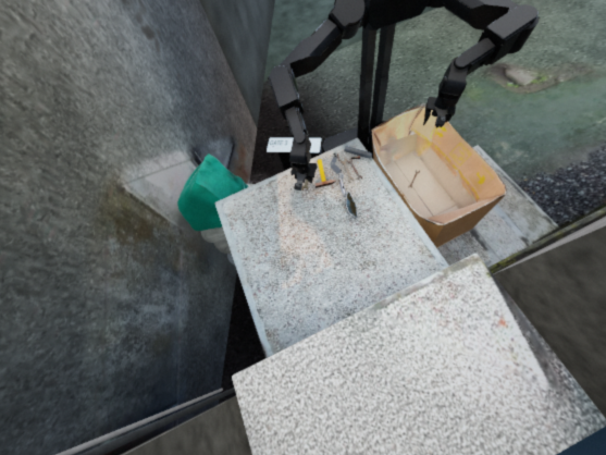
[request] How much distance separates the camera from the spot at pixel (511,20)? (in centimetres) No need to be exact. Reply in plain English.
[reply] Looks like 81 centimetres.
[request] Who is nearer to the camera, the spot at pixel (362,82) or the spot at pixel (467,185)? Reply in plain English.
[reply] The spot at pixel (467,185), it seems.
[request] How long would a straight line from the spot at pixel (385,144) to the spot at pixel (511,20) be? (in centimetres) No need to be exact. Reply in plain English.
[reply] That's roughly 59 centimetres.
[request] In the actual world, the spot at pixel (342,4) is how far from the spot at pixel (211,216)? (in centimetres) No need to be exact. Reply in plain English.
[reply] I get 109 centimetres.
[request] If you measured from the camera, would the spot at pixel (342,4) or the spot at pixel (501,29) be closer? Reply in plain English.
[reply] It's the spot at pixel (501,29).
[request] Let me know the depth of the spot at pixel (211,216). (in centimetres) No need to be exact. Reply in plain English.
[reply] Approximately 138 centimetres.
